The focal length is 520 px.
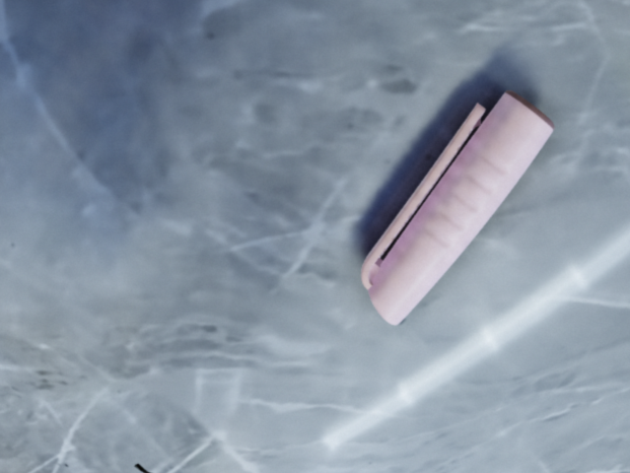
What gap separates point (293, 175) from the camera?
0.12 m

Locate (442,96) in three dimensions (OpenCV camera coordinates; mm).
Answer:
(29, -31, 111)

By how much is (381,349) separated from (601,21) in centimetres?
10.2

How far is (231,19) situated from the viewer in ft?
0.35

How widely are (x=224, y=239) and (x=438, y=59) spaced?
0.221 ft

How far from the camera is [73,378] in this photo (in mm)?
153

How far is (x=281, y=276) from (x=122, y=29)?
0.07 m

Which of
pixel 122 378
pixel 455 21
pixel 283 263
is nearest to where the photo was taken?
pixel 455 21

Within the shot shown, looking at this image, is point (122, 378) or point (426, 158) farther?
point (122, 378)

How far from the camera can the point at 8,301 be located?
5.63 inches

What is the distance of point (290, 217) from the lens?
12.6 centimetres

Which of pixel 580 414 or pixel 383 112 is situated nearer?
pixel 383 112

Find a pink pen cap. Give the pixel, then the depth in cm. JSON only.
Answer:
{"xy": [458, 225], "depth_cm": 10.9}

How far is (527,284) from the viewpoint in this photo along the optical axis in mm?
129

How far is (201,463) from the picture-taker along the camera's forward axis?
165mm

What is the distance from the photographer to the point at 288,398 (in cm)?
14.9

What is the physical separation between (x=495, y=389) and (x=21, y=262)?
146mm

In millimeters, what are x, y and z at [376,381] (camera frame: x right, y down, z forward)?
(18, 41, 144)
